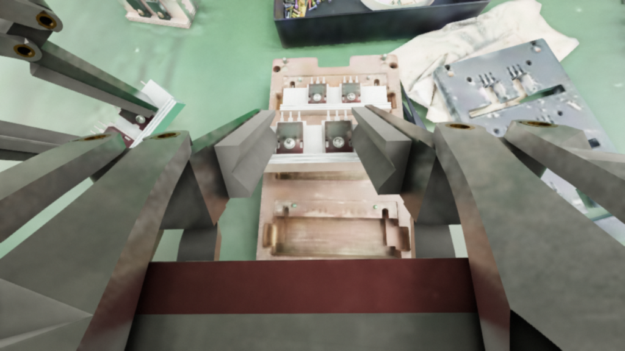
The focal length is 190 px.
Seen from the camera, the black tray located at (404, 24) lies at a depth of 209 millimeters.
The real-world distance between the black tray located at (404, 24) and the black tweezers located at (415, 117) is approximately 109 millimeters.
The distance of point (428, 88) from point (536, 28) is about 148 millimeters.
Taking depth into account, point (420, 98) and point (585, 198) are 172 millimeters apart.
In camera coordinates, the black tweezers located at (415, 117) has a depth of 190 millimeters.
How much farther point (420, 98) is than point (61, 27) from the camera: 106 millimeters.
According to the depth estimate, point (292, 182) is 155 millimeters from the camera.
